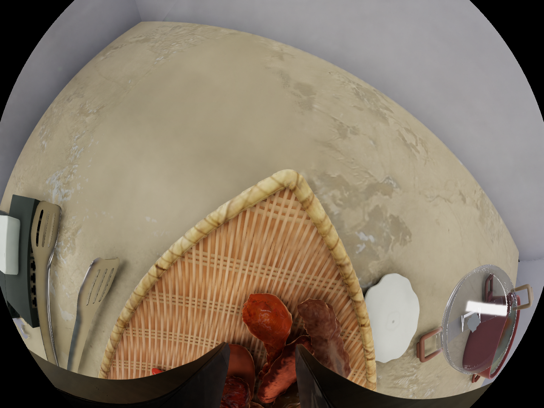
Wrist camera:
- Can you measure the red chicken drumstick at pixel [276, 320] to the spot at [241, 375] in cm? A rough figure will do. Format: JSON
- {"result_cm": 6}
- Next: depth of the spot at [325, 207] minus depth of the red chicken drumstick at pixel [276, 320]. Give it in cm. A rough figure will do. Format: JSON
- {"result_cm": 6}
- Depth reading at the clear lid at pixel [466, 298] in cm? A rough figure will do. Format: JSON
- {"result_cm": 14}
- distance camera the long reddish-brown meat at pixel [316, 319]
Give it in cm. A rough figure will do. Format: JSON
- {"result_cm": 10}
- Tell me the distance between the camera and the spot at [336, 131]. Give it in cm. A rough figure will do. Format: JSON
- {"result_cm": 18}
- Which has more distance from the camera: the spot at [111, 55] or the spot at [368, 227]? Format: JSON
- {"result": "spot at [111, 55]"}
